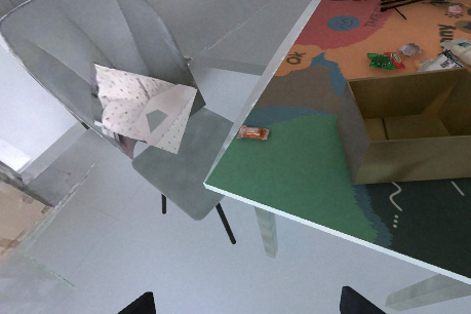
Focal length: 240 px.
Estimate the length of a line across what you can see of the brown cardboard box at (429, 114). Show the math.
Physical size: about 17.7 cm
Edge pixels: (425, 71), (437, 179)
Size in the image = sqrt((437 - 425)^2 + (179 - 71)^2) = 109 px
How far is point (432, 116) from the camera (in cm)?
45.7
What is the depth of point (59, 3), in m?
0.708
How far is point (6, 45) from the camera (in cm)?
61.1
